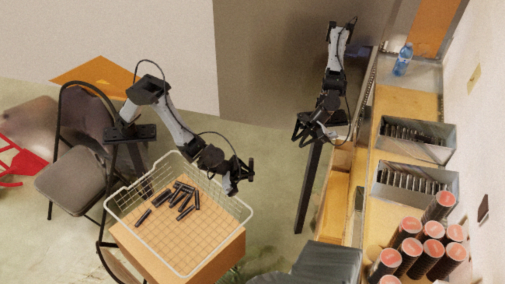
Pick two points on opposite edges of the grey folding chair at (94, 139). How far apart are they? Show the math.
Real size ≈ 65.4 cm
Edge pixels: (73, 216), (107, 97)
Size in pixels = √((107 − 73)² + (216 − 97)²) = 124 px
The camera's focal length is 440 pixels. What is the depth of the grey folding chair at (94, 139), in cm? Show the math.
Depth = focal length × real size ÷ size in pixels = 440 × 65.4 ÷ 124 = 232.1 cm
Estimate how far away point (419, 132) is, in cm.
181.8
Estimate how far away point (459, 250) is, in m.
1.358
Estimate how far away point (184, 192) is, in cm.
199.7
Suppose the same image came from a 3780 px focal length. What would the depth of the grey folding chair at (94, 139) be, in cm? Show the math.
Depth = focal length × real size ÷ size in pixels = 3780 × 65.4 ÷ 124 = 1993.6 cm
